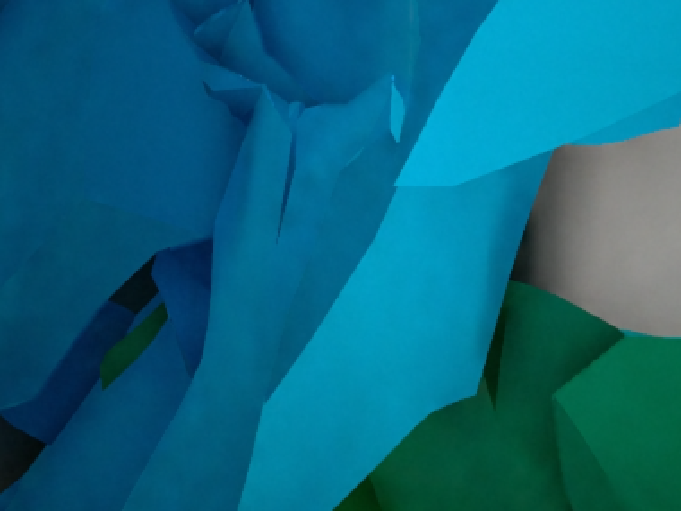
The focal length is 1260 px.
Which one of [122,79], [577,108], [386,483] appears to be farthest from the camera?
[386,483]

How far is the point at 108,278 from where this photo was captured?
6.7cm

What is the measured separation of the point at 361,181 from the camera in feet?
0.159

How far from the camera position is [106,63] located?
67 millimetres

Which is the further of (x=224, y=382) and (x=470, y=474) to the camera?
(x=470, y=474)

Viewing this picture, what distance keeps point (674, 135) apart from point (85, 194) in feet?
0.141

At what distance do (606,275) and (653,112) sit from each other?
0.096ft

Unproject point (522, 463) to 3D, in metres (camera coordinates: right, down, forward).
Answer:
(0.012, 0.013, 0.079)

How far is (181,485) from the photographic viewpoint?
0.061 metres

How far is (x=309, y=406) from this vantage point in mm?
55

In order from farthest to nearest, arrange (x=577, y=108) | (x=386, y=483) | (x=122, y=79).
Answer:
1. (x=386, y=483)
2. (x=122, y=79)
3. (x=577, y=108)

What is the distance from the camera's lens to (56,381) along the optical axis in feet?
0.307

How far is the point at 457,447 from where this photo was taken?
0.085 m

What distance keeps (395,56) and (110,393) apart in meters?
0.044

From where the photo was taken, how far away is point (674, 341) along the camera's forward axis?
0.066 m

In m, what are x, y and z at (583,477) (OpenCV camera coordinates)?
(0.013, 0.012, 0.068)

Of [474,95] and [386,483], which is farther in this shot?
[386,483]

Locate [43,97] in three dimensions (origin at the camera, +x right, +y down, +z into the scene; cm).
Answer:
(-1.6, -0.9, 7.0)

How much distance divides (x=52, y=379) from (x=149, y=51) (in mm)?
34

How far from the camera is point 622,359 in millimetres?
67

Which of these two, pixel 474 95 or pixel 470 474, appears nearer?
pixel 474 95

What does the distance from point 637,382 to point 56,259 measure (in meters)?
0.031

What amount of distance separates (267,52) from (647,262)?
0.035 m
